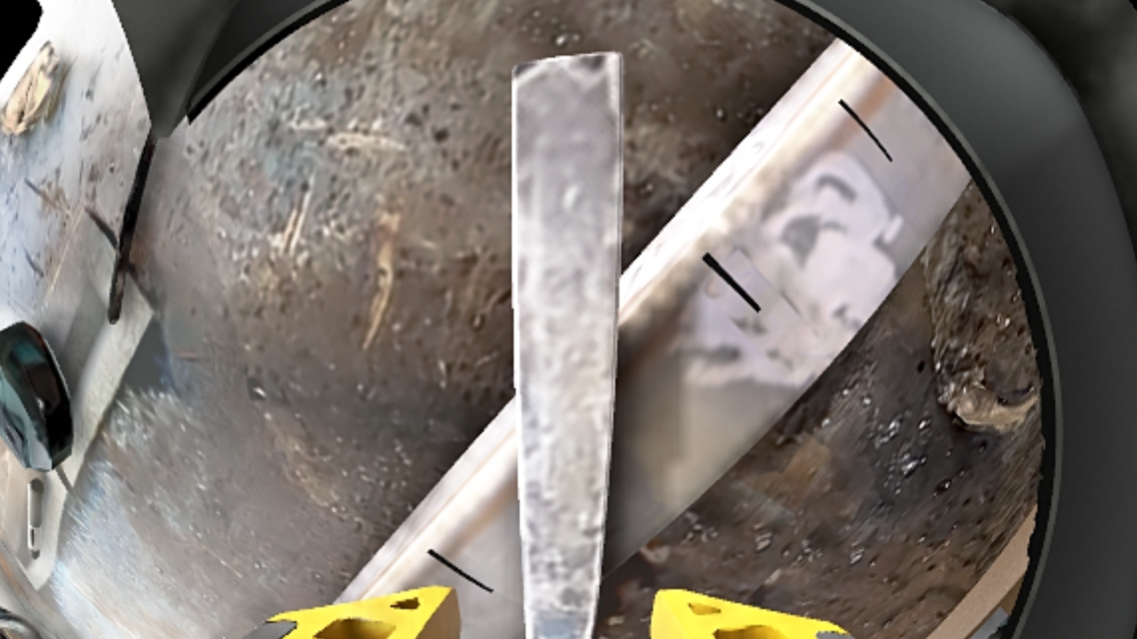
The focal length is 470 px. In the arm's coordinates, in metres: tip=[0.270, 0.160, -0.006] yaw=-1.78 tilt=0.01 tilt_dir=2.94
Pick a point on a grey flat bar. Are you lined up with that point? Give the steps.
Grey flat bar: at (572, 281)
Going straight down, the gripper lands at: (555, 544)
Error right in the image ≈ 0.003 m
Error up in the image ≈ 0.063 m
Image right, in the arm's axes = (cos(yaw), sin(yaw)) = (cos(-1.78), sin(-1.78)) = (-0.208, -0.978)
Image up, in the arm's axes = (-sin(yaw), cos(yaw)) = (0.978, -0.208)
Move = error right × image right + error up × image up = 0.003 × (-0.208, -0.978) + 0.063 × (0.978, -0.208) = (0.061, -0.016) m
Target = tip + move = (0.270, 0.160) + (0.061, -0.016) = (0.331, 0.144) m
Distance to move = √(0.061² + (-0.016)²) = 0.063 m
Lined up (within 0.02 m)? 0.063 ≥ 0.02, so no
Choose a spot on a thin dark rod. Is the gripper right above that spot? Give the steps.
Thin dark rod: at (130, 210)
Going straight down, the gripper lands at: (555, 544)
Error right in the image ≈ -0.174 m
Error up in the image ≈ 0.097 m
Image right, in the arm's axes = (cos(yaw), sin(yaw)) = (cos(-1.78), sin(-1.78)) = (-0.208, -0.978)
Image up, in the arm's axes = (-sin(yaw), cos(yaw)) = (0.978, -0.208)
Move = error right × image right + error up × image up = -0.174 × (-0.208, -0.978) + 0.097 × (0.978, -0.208) = (0.131, 0.150) m
Target = tip + move = (0.270, 0.160) + (0.131, 0.150) = (0.401, 0.310) m
Distance to move = √(0.131² + 0.150²) = 0.199 m
Lined up (within 0.02 m)? 0.199 ≥ 0.02, so no
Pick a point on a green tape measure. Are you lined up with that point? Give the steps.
Green tape measure: at (18, 357)
Going straight down, the gripper lands at: (555, 544)
Error right in the image ≈ -0.280 m
Error up in the image ≈ 0.041 m
Image right, in the arm's axes = (cos(yaw), sin(yaw)) = (cos(-1.78), sin(-1.78)) = (-0.208, -0.978)
Image up, in the arm's axes = (-sin(yaw), cos(yaw)) = (0.978, -0.208)
Move = error right × image right + error up × image up = -0.280 × (-0.208, -0.978) + 0.041 × (0.978, -0.208) = (0.098, 0.265) m
Target = tip + move = (0.270, 0.160) + (0.098, 0.265) = (0.368, 0.425) m
Distance to move = √(0.098² + 0.265²) = 0.283 m
Lined up (within 0.02 m)? 0.283 ≥ 0.02, so no
